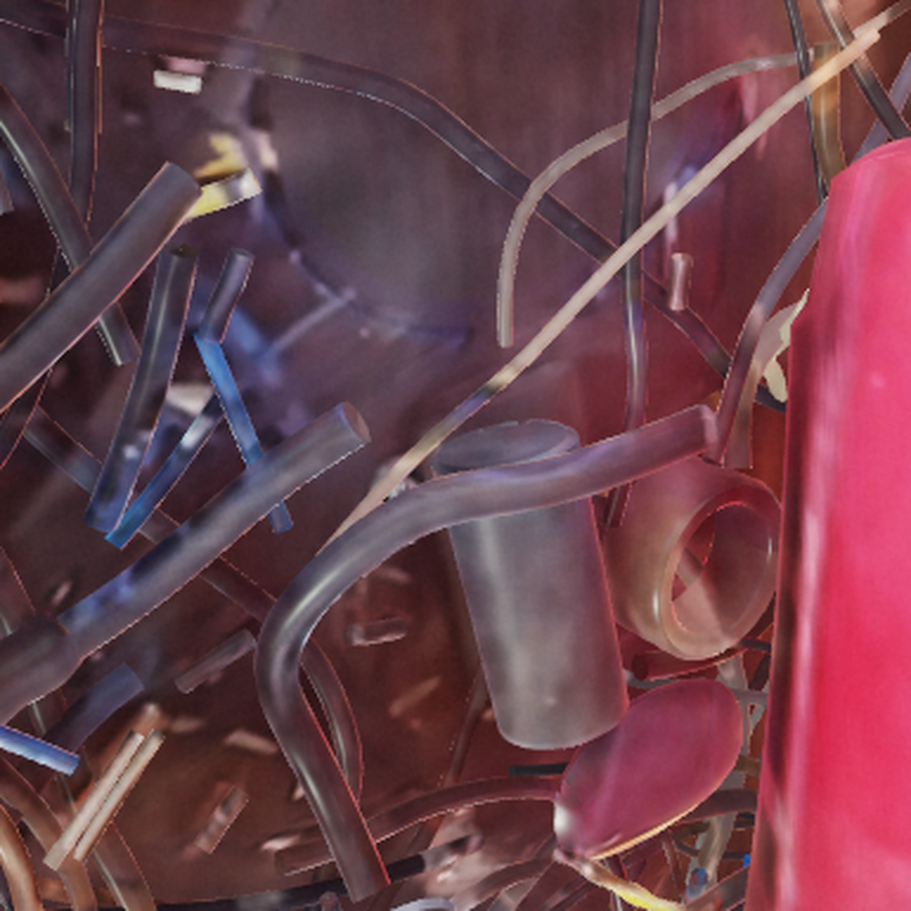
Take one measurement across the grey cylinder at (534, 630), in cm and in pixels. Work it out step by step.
True span ~ 2.2 cm
Opposite edges: (478, 642), (612, 614)
Span in pixels = sqrt((612 - 478)**2 + (642 - 614)**2) = 137 px
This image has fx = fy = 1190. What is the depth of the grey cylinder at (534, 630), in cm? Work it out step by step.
Depth = focal length * true span / span in pixels = 1190 * 2.2 / 137 = 19.1 cm
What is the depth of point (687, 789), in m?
0.22
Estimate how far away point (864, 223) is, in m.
0.14
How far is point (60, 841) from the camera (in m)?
0.16
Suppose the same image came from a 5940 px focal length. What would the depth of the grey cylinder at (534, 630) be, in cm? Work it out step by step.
Depth = focal length * true span / span in pixels = 5940 * 2.2 / 137 = 95.4 cm
